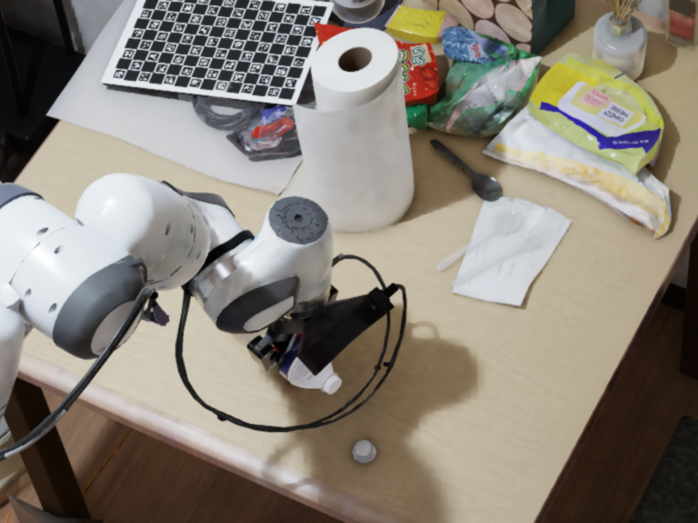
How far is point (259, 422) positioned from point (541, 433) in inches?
14.33

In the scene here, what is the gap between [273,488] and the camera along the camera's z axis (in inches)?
107.91

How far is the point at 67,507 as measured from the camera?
3405 millimetres

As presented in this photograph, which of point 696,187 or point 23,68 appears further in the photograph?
point 23,68

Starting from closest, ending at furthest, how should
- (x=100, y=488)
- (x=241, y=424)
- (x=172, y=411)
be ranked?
(x=241, y=424)
(x=172, y=411)
(x=100, y=488)

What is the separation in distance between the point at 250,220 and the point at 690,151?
2.019 feet

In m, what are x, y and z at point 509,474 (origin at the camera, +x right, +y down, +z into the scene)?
(0.202, 0.269, 2.697)

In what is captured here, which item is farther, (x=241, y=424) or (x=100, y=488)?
(x=100, y=488)

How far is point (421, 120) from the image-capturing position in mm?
2998

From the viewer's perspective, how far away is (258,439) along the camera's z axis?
108.48 inches

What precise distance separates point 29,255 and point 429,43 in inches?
42.08

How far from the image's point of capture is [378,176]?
9.276ft

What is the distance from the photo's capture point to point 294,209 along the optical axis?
248.8cm

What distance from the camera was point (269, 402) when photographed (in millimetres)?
2786

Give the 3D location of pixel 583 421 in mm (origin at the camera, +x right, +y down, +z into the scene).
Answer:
(299, 205, 2732)

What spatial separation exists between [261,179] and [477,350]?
415mm

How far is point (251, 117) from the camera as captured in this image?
119.55 inches
